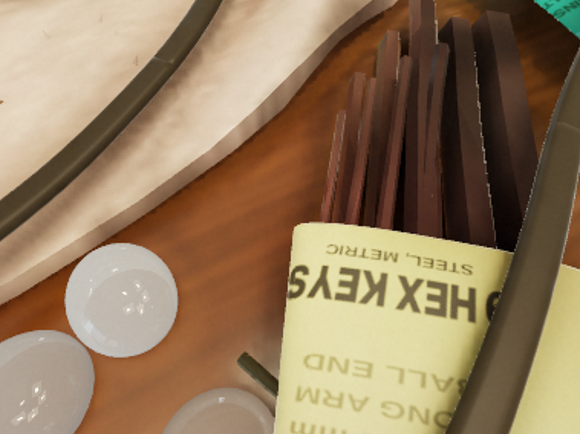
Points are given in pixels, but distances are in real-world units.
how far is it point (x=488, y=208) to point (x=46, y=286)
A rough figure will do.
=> approx. 3 in
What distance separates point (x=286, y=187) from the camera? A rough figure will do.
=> approx. 4 in
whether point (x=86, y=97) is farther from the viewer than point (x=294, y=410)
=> yep
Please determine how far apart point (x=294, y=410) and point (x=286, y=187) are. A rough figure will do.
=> approx. 2 in
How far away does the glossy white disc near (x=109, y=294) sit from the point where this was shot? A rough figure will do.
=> approx. 3 in
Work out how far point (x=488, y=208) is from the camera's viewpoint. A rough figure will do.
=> approx. 3 in
